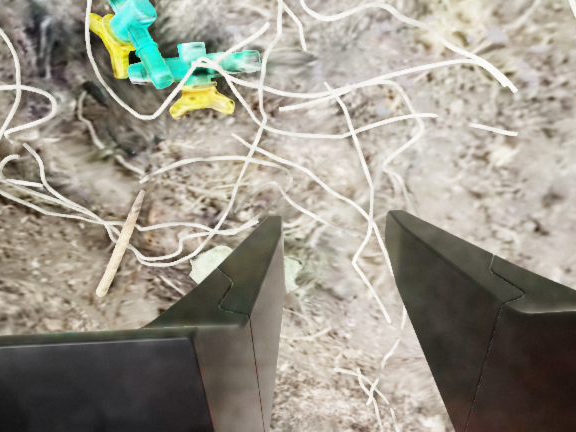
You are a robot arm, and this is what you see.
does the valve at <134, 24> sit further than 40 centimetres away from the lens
no
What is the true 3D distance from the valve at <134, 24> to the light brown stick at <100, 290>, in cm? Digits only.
22.9
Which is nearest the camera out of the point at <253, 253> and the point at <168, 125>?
point at <253, 253>
